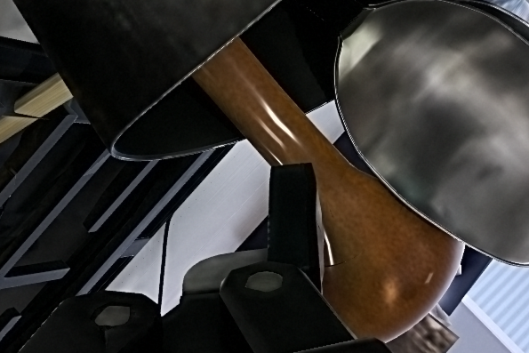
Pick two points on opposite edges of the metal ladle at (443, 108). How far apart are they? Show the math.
Physical size ≈ 6.6 cm
Opposite edges: (376, 176), (519, 33)
Size in pixels = √((519 - 376)² + (176 - 33)²) = 202 px
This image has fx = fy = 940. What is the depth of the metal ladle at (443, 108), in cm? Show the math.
Distance from the camera = focal length × physical size / size in pixels = 940 × 6.6 / 202 = 30.7 cm
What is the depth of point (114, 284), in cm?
81.4
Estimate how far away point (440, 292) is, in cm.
34.6
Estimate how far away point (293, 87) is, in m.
0.317
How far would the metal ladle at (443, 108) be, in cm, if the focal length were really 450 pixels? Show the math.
Distance from the camera = focal length × physical size / size in pixels = 450 × 6.6 / 202 = 14.7 cm
